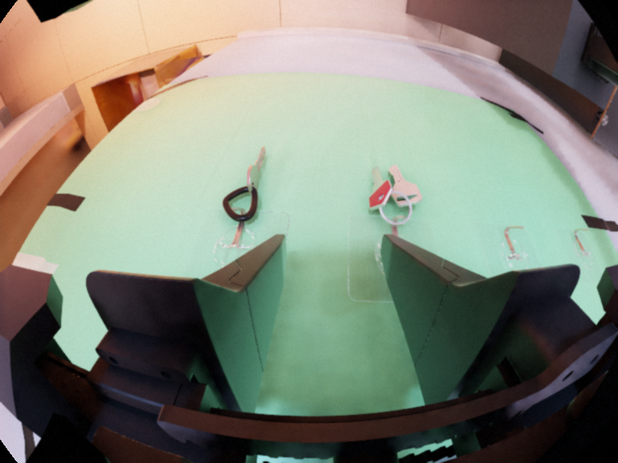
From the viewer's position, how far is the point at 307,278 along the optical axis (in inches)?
5.29

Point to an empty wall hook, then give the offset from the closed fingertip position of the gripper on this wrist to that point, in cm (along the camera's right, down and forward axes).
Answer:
(509, 256), offset (12.3, 1.1, 2.2)

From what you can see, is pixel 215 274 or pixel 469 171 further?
pixel 469 171

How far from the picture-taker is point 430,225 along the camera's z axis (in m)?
0.157

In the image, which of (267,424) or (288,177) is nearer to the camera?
(267,424)

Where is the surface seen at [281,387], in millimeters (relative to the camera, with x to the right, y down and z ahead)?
(-12, 69, 99)

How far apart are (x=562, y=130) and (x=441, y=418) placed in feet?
2.168

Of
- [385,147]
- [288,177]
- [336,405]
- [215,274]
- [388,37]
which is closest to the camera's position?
[215,274]

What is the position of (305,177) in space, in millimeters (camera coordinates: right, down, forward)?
(-3, -40, 186)

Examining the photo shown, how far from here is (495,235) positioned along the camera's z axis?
15.1cm

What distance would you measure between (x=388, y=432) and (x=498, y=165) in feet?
0.900

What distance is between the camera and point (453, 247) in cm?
14.6

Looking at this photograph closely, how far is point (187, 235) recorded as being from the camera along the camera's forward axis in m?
0.152

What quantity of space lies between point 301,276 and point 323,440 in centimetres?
11.0

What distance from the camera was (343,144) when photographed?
8.44 inches

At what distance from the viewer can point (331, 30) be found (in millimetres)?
668

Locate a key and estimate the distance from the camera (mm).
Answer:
(253,183), 168 mm

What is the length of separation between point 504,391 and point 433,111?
331 mm

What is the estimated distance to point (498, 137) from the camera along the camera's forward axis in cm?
24.7

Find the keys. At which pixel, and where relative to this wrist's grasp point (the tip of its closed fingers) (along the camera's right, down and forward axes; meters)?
[401, 186], offset (0.051, -0.036, 0.051)
